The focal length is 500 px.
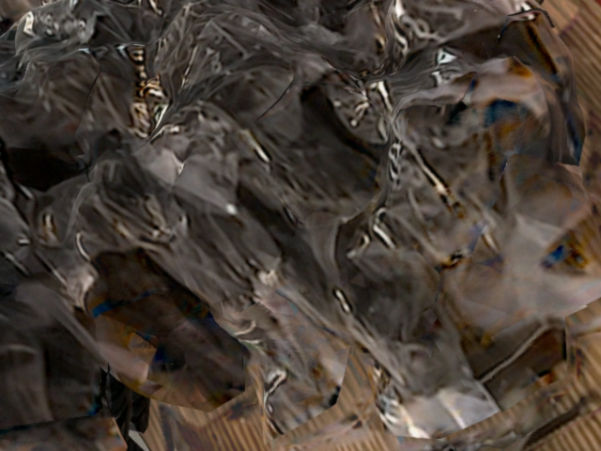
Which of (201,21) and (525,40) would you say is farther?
(201,21)

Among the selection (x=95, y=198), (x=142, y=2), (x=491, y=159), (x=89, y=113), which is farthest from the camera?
(x=142, y=2)

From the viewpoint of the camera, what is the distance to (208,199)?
252mm

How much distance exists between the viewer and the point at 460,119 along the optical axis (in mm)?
227

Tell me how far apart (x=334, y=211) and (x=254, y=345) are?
89mm

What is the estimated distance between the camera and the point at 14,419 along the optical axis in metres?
0.24

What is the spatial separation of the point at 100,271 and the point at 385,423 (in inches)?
6.67

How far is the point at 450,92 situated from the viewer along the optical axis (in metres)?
0.22

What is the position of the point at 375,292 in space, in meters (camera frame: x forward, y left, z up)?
(0.253, -0.037, -0.034)

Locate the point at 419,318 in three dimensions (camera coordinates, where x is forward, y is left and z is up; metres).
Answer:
(0.251, -0.059, -0.047)

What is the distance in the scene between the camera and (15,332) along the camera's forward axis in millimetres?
250

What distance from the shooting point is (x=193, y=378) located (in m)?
0.29

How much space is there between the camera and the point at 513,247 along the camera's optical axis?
0.804ft

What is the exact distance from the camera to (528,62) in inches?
9.33

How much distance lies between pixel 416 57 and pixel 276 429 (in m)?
0.21

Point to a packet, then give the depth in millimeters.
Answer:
[202, 63], 265 millimeters

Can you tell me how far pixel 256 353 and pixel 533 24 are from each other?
22.0cm

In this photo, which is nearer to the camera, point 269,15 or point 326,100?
point 326,100
